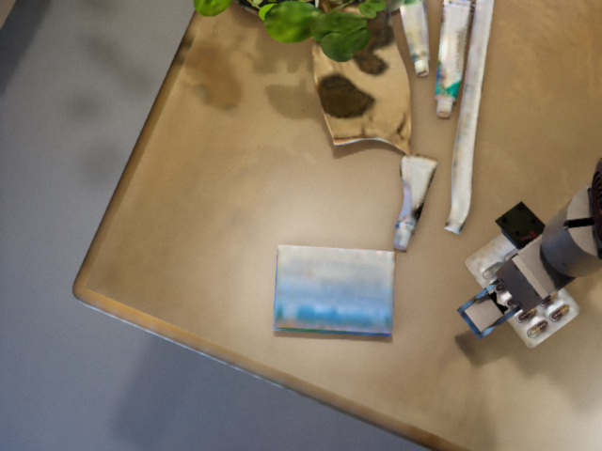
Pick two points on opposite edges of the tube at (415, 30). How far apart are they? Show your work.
Real size ≈ 2.2 cm
Opposite edges: (404, 32), (427, 30)
Size in the image = √((427 − 404)² + (32 − 30)²) = 23 px
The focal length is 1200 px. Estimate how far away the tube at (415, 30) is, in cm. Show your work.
Distance = focal length × real size ÷ size in the image = 1200 × 2.2 ÷ 23 = 114.8 cm
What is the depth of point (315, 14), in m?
0.94
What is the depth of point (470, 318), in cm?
99.2
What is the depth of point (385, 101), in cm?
110.7
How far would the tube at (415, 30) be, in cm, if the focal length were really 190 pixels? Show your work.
Distance = focal length × real size ÷ size in the image = 190 × 2.2 ÷ 23 = 18.2 cm
